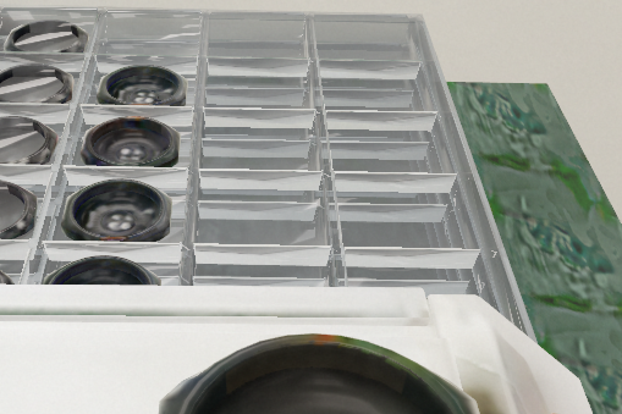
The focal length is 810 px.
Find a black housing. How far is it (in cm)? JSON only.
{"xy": [159, 149], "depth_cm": 44.8}
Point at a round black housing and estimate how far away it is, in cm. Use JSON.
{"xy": [161, 92], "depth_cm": 49.2}
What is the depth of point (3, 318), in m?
0.280
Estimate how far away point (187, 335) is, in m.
0.273
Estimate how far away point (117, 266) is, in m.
0.371
